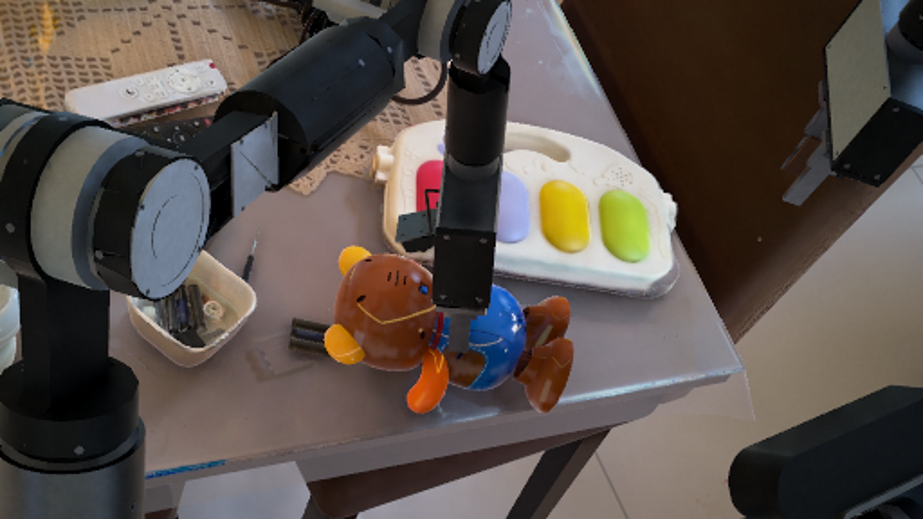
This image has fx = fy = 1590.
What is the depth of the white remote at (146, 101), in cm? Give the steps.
Real span ≈ 4.3 cm
Opposite edges: (140, 74), (150, 118)
Span in pixels = sqrt((150 - 140)^2 + (118 - 74)^2) = 45 px
Depth = focal length * real span / span in pixels = 1590 * 4.3 / 45 = 151.9 cm
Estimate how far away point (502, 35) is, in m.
1.081
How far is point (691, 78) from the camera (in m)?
1.738
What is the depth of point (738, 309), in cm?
171.1
